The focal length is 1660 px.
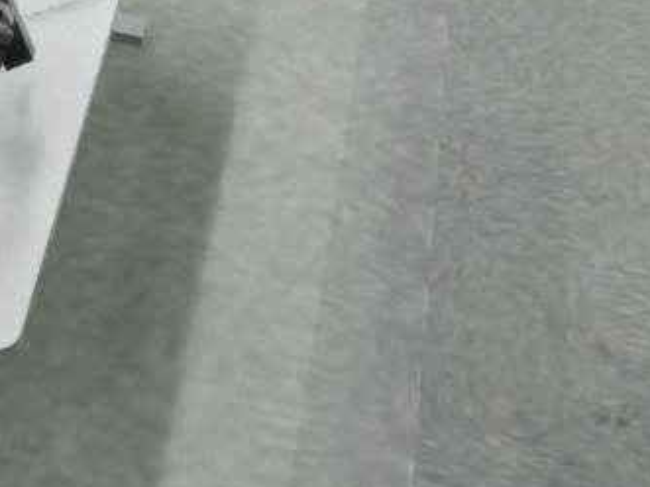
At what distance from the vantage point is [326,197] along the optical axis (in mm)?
3618

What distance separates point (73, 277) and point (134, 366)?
24.8 cm

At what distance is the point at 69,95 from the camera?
262.2 centimetres

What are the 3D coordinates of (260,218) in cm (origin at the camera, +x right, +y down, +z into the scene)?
(-13.8, -5.2, 354.5)

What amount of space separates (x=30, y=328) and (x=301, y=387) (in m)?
0.544

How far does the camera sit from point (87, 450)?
3.095 metres

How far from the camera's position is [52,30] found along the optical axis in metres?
2.714

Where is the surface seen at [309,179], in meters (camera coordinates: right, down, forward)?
(-0.035, -0.140, 3.644)

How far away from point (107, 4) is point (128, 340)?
30.55 inches

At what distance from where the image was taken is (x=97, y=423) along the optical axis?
10.295 feet

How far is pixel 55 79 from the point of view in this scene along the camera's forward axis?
103.94 inches

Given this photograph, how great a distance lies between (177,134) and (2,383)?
77.6cm

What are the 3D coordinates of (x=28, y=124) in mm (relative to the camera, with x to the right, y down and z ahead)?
(-461, -184, 2565)

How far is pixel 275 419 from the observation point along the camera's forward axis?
10.541 ft

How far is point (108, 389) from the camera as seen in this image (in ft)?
10.472

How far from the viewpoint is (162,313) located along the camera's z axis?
3.335 metres
